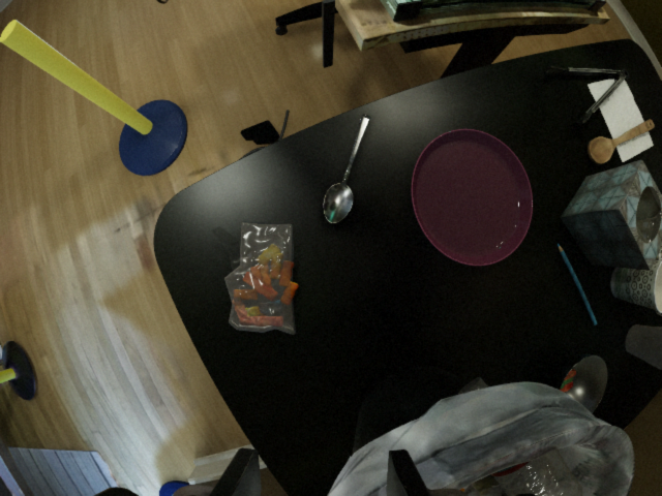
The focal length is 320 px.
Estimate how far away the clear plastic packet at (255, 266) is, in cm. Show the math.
Real size ≈ 14.0 cm
Opposite edges: (251, 222), (262, 332)
Size in pixels = √((262 − 251)² + (332 − 222)²) = 111 px
Depth = focal length × real size ÷ size in pixels = 320 × 14.0 ÷ 111 = 40.4 cm
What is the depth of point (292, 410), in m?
0.41
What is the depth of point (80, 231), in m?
1.12
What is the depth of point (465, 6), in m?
0.36
